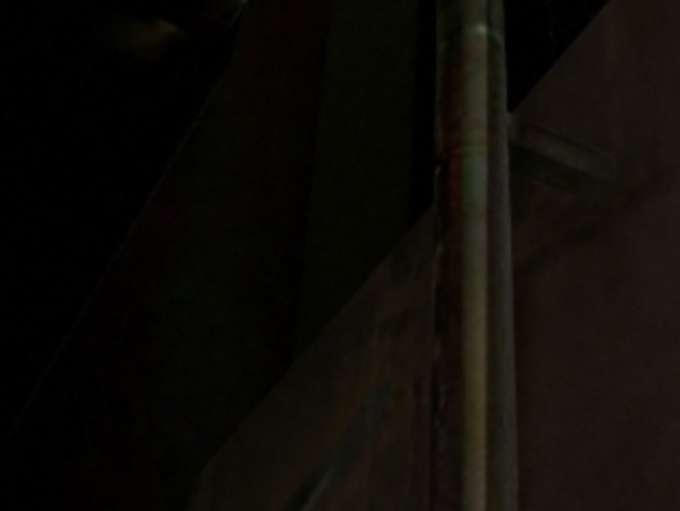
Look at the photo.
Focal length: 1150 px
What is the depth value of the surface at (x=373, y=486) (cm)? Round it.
26 centimeters
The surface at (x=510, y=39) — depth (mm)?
683 millimeters
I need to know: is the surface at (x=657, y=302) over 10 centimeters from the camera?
Yep
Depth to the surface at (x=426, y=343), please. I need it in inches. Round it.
10 inches
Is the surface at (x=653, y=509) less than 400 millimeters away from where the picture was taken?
Yep
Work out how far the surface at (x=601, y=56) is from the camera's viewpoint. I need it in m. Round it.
0.22 meters
